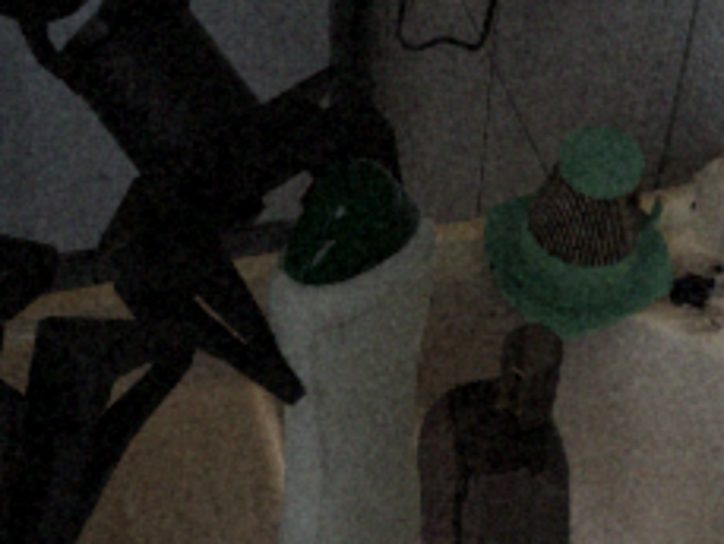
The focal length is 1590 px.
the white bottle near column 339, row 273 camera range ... 591 mm
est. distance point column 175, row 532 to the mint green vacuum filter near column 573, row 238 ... 284 mm
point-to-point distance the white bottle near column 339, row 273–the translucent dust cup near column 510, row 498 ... 270 mm
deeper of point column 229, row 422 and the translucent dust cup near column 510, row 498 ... point column 229, row 422
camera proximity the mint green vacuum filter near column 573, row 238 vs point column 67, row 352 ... point column 67, row 352
